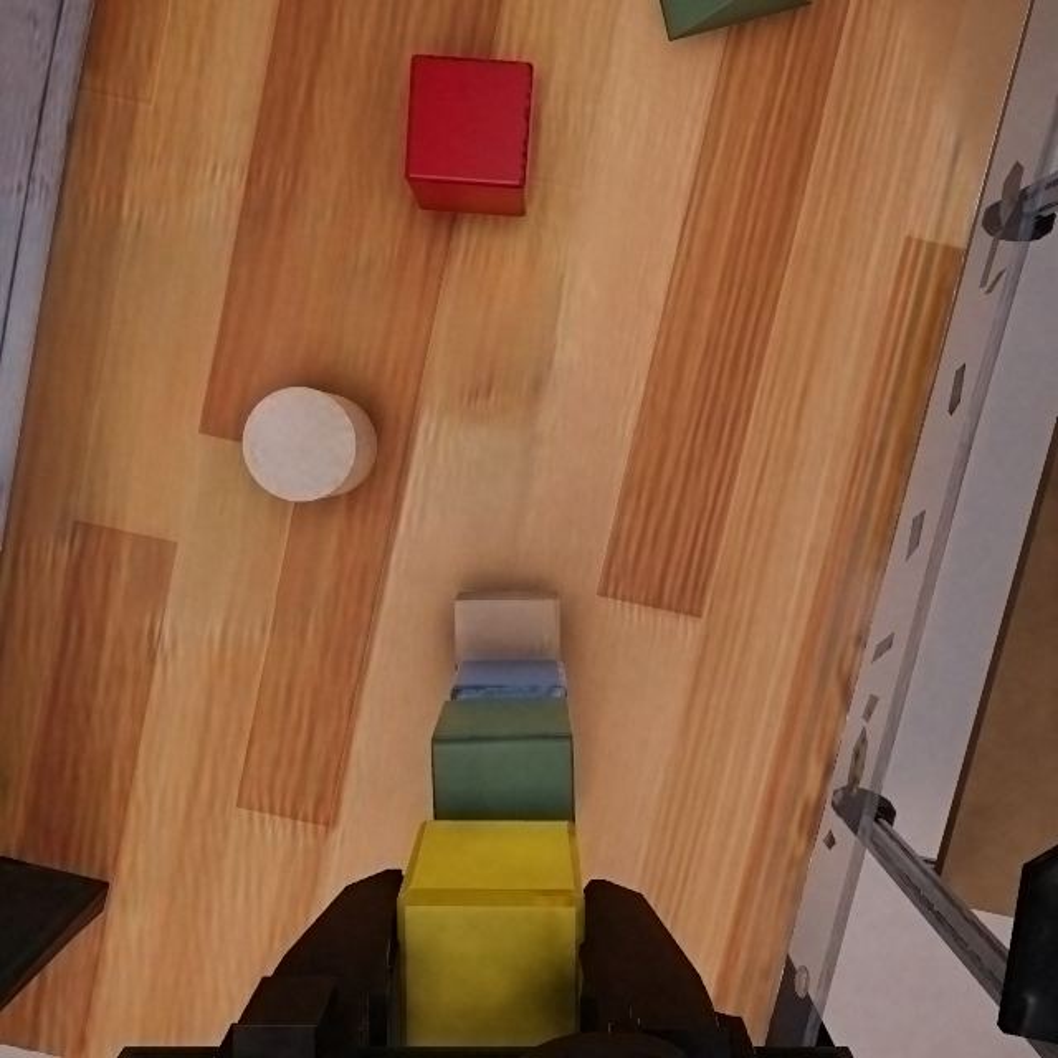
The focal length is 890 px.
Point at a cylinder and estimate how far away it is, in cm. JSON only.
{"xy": [328, 437], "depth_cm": 22.1}
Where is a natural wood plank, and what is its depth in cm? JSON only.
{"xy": [518, 637], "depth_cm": 24.1}
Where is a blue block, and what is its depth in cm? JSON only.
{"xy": [546, 680], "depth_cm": 21.8}
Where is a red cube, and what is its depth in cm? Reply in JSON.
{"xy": [493, 106], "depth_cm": 21.4}
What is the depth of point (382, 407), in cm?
25.0
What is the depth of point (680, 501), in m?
0.25
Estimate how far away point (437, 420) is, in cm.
25.0
